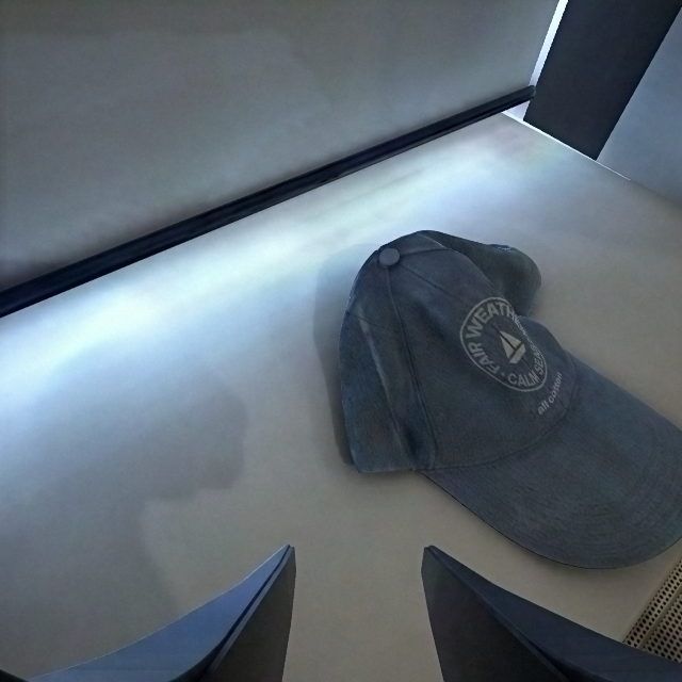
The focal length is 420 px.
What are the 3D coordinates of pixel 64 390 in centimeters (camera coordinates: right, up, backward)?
(-19.6, -3.5, -29.6)

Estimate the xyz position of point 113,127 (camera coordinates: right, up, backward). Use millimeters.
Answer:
(-142, 134, -261)

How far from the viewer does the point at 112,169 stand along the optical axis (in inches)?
10.93

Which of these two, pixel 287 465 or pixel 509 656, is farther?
pixel 287 465

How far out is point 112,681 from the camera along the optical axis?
41mm

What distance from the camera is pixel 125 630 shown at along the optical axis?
21.7cm

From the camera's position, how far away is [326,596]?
9.05 inches

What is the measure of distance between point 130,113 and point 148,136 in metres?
0.018

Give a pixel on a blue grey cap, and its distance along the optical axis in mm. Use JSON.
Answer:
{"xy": [454, 354], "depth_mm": 261}

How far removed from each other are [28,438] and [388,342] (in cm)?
24.5

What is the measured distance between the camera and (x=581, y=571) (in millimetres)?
242

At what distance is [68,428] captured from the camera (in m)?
0.279

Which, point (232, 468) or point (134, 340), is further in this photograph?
point (134, 340)

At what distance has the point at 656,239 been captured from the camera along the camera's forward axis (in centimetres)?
42.1

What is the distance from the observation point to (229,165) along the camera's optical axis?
1.081 feet

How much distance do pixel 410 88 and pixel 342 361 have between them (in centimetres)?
28.1

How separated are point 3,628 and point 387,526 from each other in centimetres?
20.9

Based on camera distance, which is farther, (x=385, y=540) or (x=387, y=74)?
(x=387, y=74)
